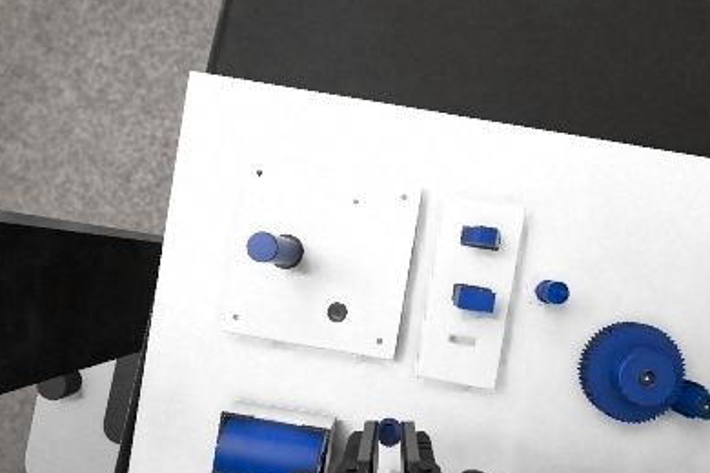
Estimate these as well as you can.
I can touch the small blue cylindrical connector @ x=561, y=291 with my fingertips by moving 9 centimetres to the right, 7 centimetres up and 3 centimetres forward.
The gap between the jaw tips and the small blue gear @ x=692, y=393 is about 19 centimetres.
To face the blue block @ x=486, y=237 head-on, the arm should shift in its camera frame up.
For a straight-on approach to the large blue cylinder @ x=277, y=459, shift the end effector 6 centimetres to the left and 2 centimetres down.
Of the blue peg @ x=257, y=246 and the large blue gear @ x=603, y=379, the one closer to the gripper's fingertips is the blue peg.
The blue block @ x=486, y=237 is positioned to the gripper's right.
The axial distance from the jaws to the blue block @ x=486, y=237 is 4 centimetres.
